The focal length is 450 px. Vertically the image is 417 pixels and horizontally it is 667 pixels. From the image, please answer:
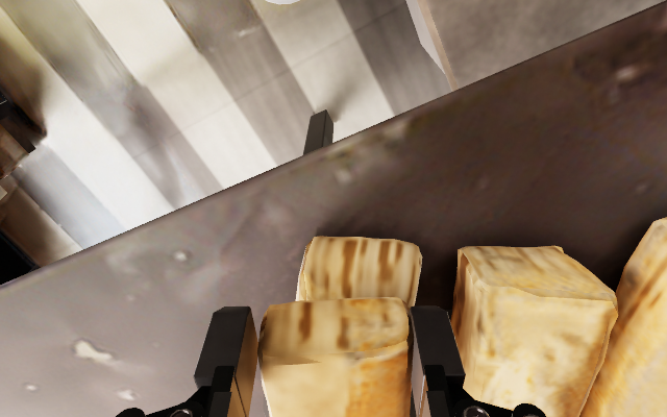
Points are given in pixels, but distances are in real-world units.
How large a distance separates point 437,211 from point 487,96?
0.036 m

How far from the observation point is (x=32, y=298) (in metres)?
0.154

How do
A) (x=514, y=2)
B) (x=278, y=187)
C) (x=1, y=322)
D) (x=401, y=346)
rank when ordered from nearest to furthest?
(x=401, y=346) → (x=278, y=187) → (x=1, y=322) → (x=514, y=2)

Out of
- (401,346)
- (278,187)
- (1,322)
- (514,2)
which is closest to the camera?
(401,346)

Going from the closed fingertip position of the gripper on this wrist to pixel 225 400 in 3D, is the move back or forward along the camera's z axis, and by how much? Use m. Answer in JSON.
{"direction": "back", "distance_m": 0.025}

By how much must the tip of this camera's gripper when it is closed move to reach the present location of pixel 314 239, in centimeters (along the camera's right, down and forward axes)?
(-0.6, -2.0, 2.9)

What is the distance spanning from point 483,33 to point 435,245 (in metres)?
0.472

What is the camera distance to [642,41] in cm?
10.8

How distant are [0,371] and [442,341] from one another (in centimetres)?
17.6

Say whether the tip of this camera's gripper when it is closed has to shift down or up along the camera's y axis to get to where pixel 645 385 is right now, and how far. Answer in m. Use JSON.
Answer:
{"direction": "down", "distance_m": 0.025}

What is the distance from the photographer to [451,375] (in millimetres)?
89

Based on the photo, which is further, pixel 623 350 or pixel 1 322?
pixel 1 322

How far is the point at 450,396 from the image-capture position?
0.291ft

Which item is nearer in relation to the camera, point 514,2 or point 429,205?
point 429,205

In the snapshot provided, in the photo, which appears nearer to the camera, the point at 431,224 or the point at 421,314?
the point at 421,314

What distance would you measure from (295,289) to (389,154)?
57mm

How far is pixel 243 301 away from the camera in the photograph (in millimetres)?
153

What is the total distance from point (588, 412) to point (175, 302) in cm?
15.0

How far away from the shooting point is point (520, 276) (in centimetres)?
12.4

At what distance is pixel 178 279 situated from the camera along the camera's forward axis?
0.149 metres

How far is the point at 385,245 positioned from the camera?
13.3 centimetres

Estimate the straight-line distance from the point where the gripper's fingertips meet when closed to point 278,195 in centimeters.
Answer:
4.4

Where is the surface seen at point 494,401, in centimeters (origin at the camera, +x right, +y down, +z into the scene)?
(4.9, 5.9, 13.7)

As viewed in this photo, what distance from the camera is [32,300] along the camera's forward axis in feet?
0.508

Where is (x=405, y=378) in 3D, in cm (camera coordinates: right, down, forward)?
(1.7, 4.0, 10.5)

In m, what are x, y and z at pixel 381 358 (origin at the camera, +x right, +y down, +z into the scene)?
(0.011, 0.033, 0.100)
